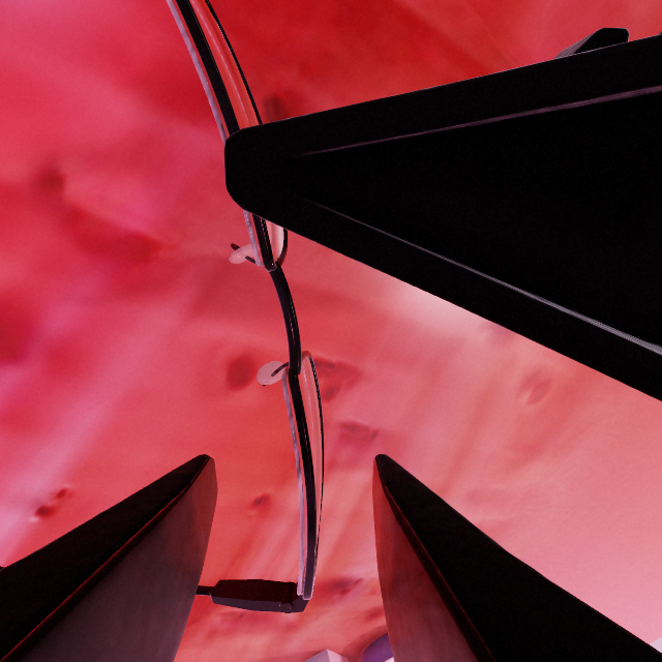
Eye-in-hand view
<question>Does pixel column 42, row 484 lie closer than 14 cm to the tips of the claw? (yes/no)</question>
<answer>No.</answer>
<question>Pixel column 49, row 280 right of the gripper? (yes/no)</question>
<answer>No.</answer>
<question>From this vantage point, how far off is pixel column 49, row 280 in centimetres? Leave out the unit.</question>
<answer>24.6</answer>
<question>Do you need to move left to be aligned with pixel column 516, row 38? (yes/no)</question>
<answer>No.</answer>
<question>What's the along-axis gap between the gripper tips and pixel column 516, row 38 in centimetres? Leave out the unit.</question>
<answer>19.6</answer>
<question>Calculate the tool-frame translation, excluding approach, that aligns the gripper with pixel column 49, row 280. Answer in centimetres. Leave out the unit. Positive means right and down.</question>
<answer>-12.7, 2.0</answer>
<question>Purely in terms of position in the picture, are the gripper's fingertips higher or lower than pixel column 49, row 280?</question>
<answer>Lower.</answer>
